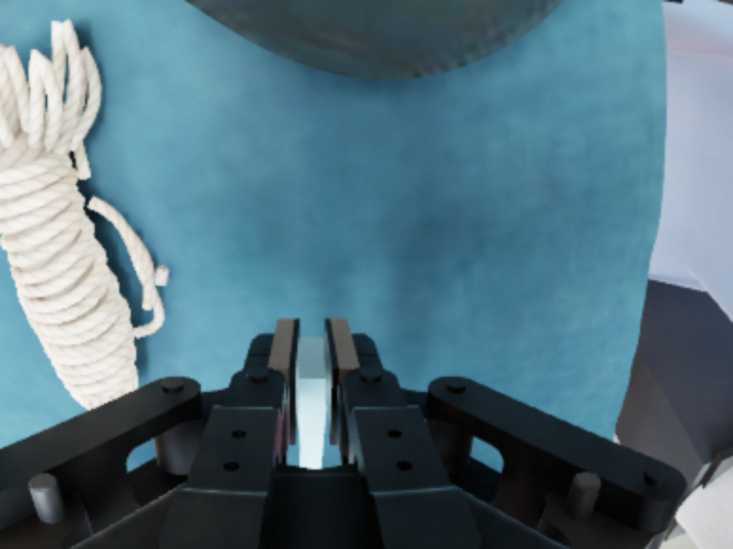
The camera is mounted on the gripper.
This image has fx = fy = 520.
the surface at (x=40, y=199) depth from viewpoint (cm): 14
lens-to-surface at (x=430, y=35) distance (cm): 15
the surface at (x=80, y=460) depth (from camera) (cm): 8
